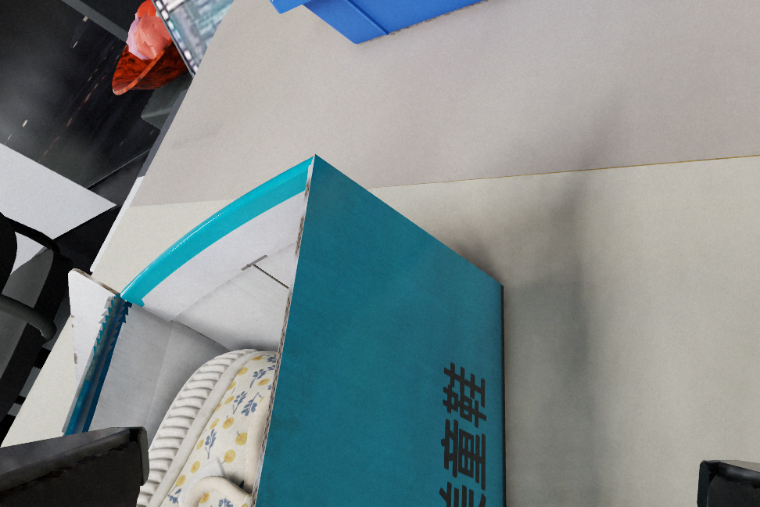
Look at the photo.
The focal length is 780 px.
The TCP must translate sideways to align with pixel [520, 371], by 1.5 in to the right.
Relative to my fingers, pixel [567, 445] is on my right.
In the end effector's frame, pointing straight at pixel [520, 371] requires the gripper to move down.
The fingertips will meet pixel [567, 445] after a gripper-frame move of 1.9 in to the right, 3.7 in down and 5.9 in forward.
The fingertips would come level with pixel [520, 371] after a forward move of 7.1 in.
